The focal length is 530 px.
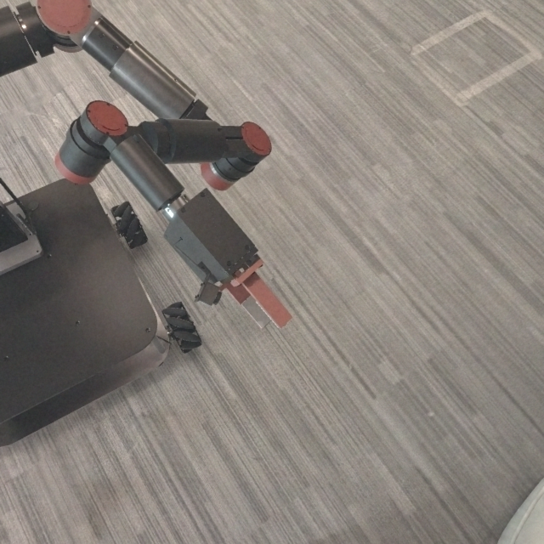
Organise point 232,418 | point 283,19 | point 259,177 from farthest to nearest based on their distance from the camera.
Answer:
point 283,19
point 259,177
point 232,418

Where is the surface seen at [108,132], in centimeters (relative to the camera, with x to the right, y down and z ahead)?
(-18.3, -15.6, 59.0)

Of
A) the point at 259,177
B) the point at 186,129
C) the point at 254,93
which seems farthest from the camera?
the point at 254,93

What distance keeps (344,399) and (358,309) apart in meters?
0.289

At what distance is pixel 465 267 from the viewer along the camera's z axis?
174.7cm

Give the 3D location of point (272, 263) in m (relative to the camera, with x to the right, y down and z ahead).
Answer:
(0.001, -0.027, 1.761)

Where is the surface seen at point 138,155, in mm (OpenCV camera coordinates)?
(-148, -129, 589)

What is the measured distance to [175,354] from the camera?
163.3cm

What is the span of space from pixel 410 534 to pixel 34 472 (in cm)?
105.4

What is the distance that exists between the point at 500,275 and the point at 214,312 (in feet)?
3.084

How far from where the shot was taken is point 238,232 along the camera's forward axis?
0.562 metres

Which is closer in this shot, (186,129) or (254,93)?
(186,129)

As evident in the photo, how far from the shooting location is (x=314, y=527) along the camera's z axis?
4.667 ft

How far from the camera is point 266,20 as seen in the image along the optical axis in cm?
225.5

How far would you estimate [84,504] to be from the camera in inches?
57.24

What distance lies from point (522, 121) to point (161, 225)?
4.619 feet

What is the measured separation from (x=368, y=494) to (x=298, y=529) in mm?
213

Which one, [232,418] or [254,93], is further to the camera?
[254,93]

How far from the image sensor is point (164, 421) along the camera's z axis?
60.90 inches

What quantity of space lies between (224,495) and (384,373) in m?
0.582

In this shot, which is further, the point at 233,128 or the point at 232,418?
the point at 232,418

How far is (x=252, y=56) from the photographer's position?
2.167 meters

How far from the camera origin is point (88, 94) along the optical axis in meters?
2.090
